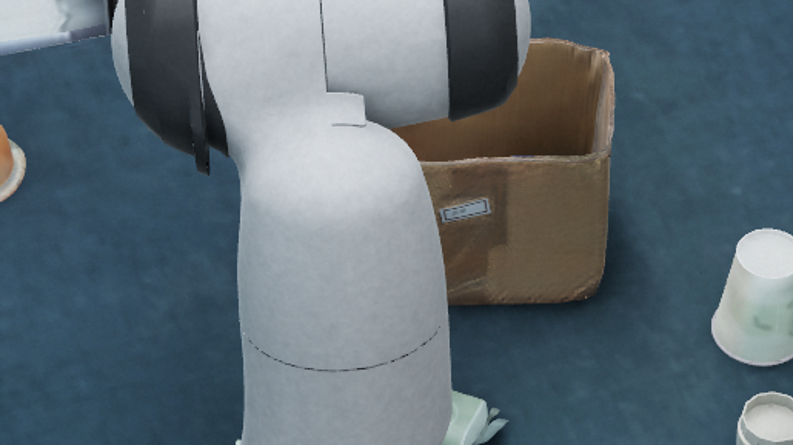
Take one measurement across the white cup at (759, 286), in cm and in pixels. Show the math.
Physical size ≈ 10.5 cm
Endpoints: (759, 229), (759, 364)
Size in the image = 364 - 229 = 135 px
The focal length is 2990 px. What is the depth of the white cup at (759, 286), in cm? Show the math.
Distance from the camera = focal length × physical size / size in the image = 2990 × 10.5 / 135 = 232.6 cm
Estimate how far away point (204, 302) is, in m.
2.306
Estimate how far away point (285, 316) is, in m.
1.524
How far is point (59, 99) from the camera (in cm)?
246.1
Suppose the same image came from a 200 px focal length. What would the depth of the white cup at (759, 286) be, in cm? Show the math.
Distance from the camera = focal length × physical size / size in the image = 200 × 10.5 / 135 = 15.6 cm
